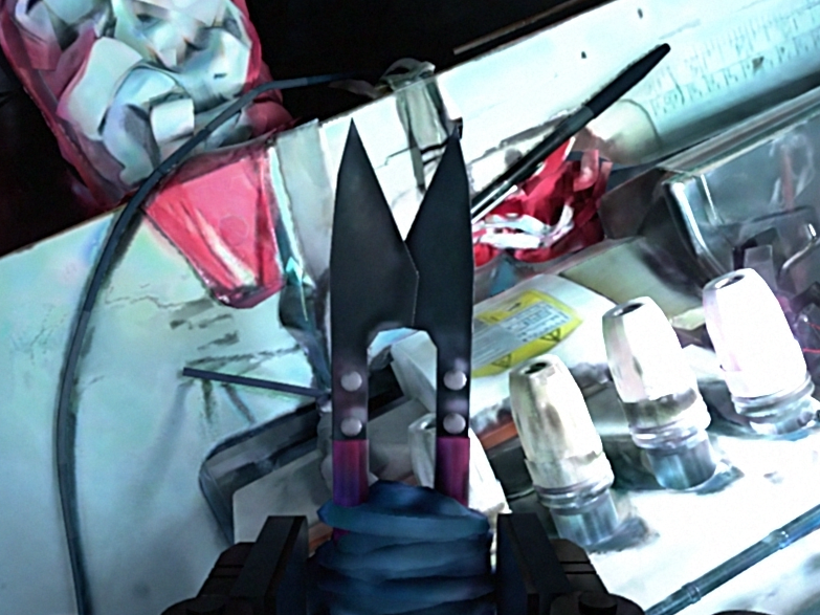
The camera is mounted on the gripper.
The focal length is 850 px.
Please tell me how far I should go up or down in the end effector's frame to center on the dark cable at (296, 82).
up by 13.2 centimetres
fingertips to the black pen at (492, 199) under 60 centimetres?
yes
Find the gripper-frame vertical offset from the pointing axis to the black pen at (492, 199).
up by 7.2 centimetres
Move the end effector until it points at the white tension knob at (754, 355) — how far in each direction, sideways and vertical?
right by 9.4 centimetres; up by 2.7 centimetres
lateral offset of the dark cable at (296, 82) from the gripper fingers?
left by 5.4 centimetres
